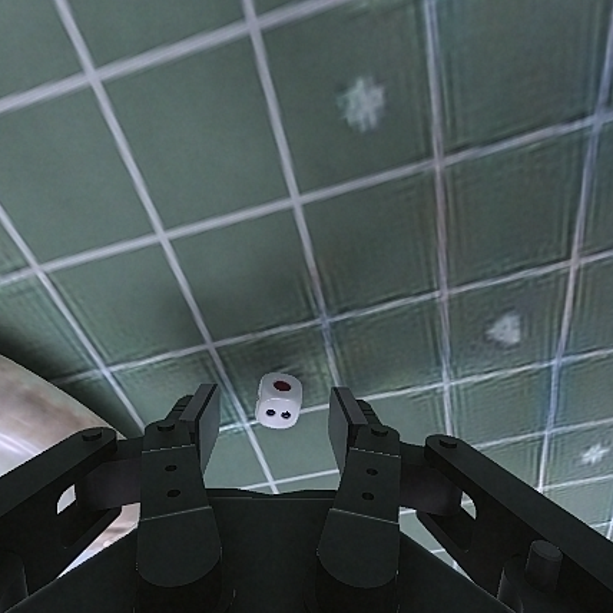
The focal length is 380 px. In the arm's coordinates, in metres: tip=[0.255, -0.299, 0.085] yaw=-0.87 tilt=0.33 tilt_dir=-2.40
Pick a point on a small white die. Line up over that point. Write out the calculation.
Small white die: pixel (281, 388)
Going straight down, the gripper lands at: (274, 406)
Gap right in the picture ≈ 0.003 m
Gap up in the picture ≈ 0.003 m
Picture right, in the arm's axes = (cos(yaw), sin(yaw)) = (cos(-0.87), sin(-0.87)) = (0.645, -0.764)
Picture up, in the arm's axes = (-sin(yaw), cos(yaw)) = (0.764, 0.645)
Move = gap right · picture right + gap up · picture up = 0.003 · (0.645, -0.764) + 0.003 · (0.764, 0.645) = (0.004, 0.000) m
New position = tip + move = (0.255, -0.299) + (0.004, 0.000) = (0.259, -0.299) m
Length of the move = √(0.004² + 0.000²) = 0.004 m
Lined up before the move (within 0.02 m)? 0.004 < 0.02, so yes
